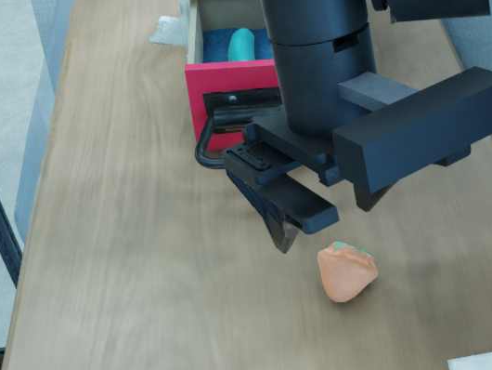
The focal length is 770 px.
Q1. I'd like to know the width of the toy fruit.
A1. 38 mm

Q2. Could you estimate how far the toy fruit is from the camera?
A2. 521 mm

